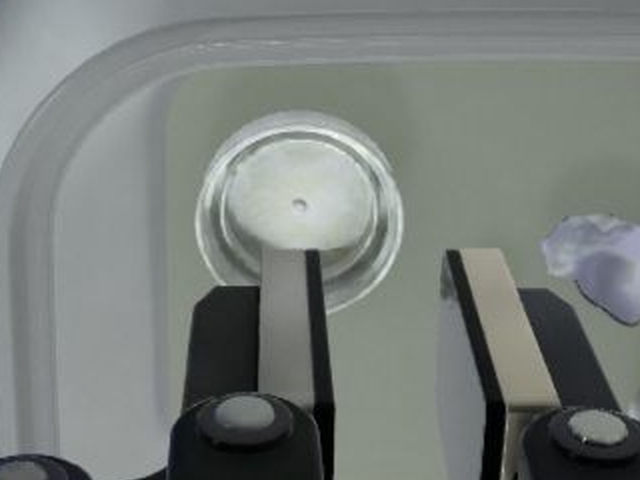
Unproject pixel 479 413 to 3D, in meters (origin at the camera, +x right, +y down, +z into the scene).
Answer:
(0.014, 0.016, 0.115)

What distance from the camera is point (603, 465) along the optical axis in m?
0.10

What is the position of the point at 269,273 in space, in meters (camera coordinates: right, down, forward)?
(-0.005, 0.003, 0.133)

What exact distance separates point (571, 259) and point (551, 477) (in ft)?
0.36

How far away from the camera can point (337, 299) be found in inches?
7.87

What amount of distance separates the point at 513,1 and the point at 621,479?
0.11m

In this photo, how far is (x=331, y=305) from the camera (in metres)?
0.20

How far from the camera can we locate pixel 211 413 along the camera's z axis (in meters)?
0.10

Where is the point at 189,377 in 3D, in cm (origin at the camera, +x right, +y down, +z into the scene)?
(-1.3, 1.3, 12.0)

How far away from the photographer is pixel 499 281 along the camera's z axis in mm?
133

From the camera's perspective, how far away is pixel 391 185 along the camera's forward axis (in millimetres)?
191

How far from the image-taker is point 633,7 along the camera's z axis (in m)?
0.19

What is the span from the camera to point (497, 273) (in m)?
0.14

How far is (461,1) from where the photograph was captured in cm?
19.2
